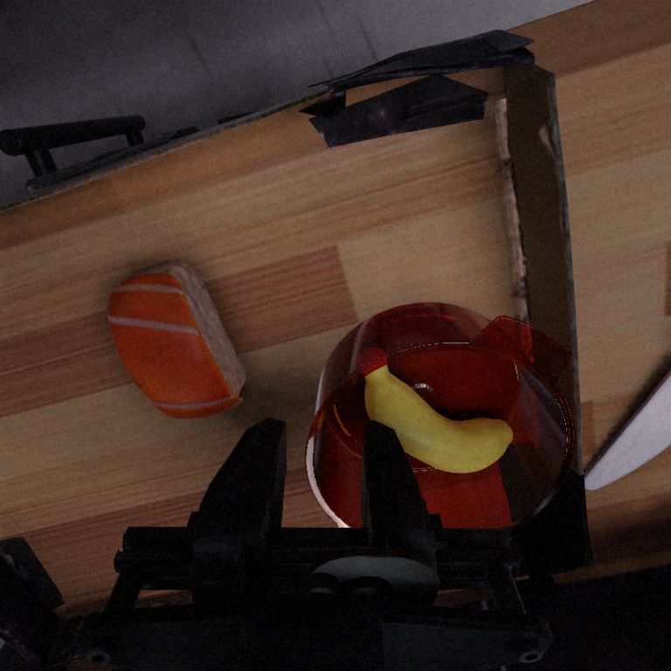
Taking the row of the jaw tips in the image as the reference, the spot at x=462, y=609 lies below it.
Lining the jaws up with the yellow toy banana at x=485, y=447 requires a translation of 6 centimetres to the right and 1 centimetre down.
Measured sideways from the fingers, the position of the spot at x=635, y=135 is 10 centimetres to the right.
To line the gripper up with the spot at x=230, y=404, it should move 3 centimetres to the left and 1 centimetre up.
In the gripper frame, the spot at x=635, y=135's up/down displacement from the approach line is 9 centimetres up.
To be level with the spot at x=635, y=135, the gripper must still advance 3 centimetres.
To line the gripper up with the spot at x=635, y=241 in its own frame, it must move 6 centimetres up.
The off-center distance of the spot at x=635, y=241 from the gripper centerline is 11 centimetres to the right.
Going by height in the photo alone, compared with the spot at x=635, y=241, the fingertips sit lower.
